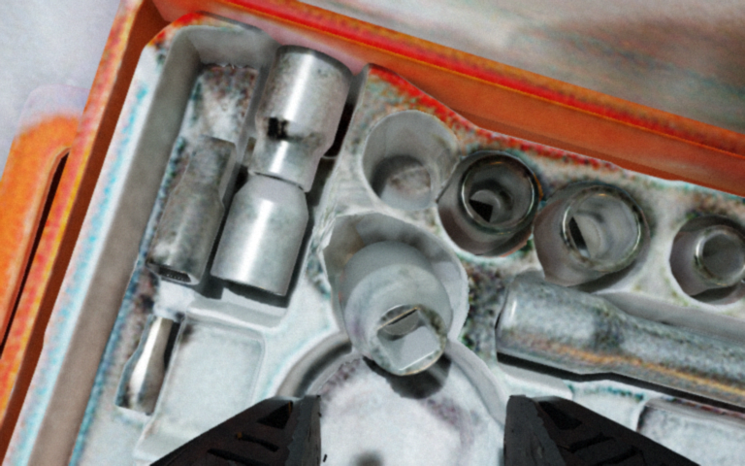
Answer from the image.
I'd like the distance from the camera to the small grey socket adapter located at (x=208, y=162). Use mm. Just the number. 120
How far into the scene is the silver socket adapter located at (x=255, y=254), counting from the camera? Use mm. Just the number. 117
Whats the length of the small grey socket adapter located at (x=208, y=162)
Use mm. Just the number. 25
